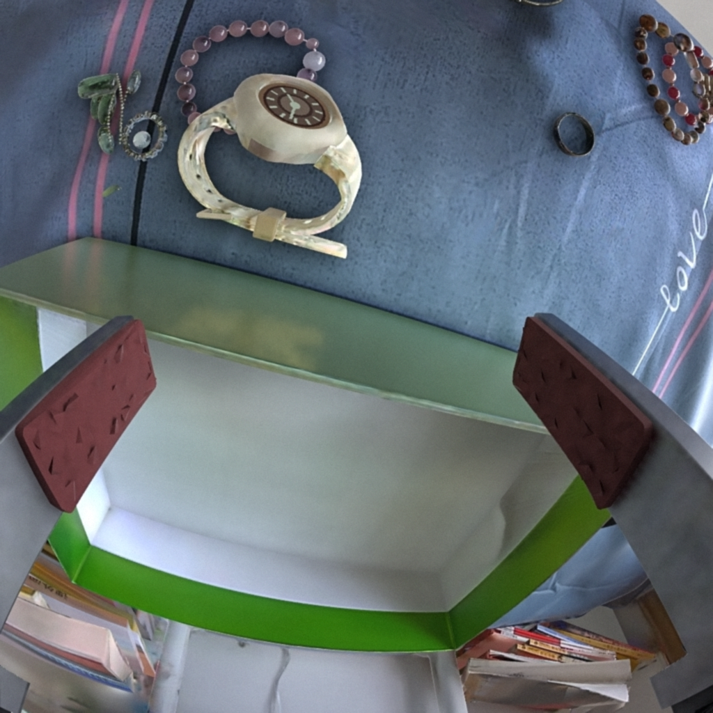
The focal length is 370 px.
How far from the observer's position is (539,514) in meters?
0.183

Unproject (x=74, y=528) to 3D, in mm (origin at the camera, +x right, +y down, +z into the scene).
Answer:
(-175, 107, 161)

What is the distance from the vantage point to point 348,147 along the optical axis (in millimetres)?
112

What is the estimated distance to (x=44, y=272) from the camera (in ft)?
0.301

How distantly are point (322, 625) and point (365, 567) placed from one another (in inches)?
2.57

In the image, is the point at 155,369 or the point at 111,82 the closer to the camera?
the point at 111,82

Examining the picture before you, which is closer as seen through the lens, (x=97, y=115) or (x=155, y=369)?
(x=97, y=115)

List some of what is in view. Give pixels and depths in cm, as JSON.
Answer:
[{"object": "cream wristwatch", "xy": [316, 131], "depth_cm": 9.9}, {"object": "green stone jewellery", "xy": [85, 86], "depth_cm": 9.3}, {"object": "brown bead bracelet", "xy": [688, 137], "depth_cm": 11.3}, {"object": "thick book", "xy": [101, 652], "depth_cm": 13.6}, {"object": "pink bead bracelet", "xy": [188, 92], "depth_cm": 10.9}]

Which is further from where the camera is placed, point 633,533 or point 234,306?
point 234,306

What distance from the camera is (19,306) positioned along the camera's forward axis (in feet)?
0.322

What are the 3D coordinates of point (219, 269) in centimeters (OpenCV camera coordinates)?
(-5.9, -3.7, 14.6)

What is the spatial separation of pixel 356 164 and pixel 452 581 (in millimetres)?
286

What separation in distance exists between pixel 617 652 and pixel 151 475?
633mm

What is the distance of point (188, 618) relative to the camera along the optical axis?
0.567ft

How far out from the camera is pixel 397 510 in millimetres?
224

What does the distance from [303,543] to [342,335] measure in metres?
0.187

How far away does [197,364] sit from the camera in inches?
6.65

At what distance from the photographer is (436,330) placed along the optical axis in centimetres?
16.4
